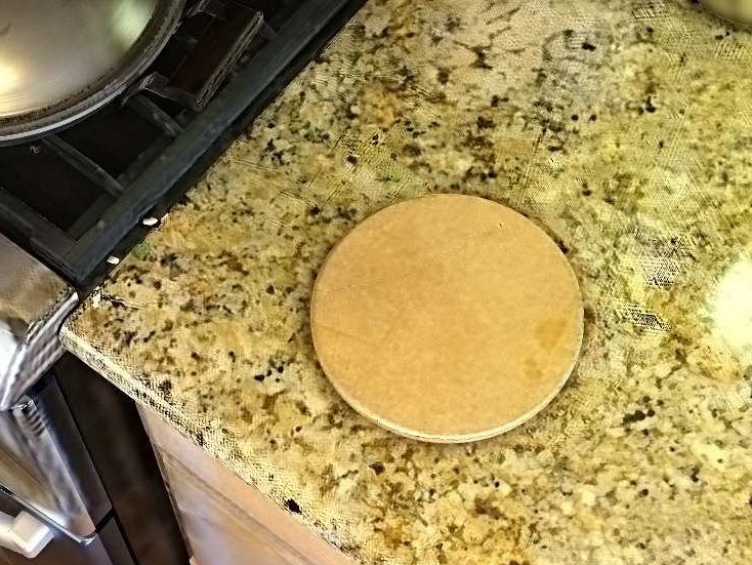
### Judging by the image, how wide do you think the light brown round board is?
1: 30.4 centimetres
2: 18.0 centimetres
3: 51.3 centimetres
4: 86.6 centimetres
2

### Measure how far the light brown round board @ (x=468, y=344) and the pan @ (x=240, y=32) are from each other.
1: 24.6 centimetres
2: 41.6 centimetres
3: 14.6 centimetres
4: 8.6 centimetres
1

